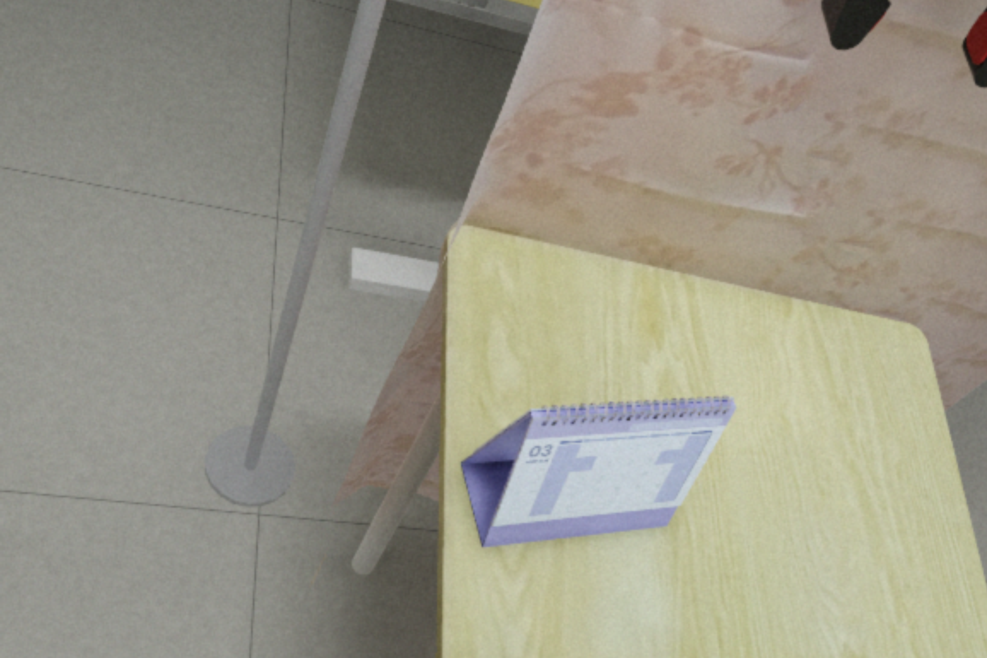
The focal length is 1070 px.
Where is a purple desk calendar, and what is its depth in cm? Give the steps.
Position in the image: (629, 464)
Edges: (464, 482), (710, 454)
Span in the image = √((710 − 464)² + (482 − 454)²) = 248 px
Real span ≈ 22.2 cm
Depth = focal length × real span / span in the image = 1070 × 22.2 / 248 = 95.8 cm
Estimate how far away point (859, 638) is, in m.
1.048
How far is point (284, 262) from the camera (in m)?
1.913
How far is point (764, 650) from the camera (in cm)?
100.2
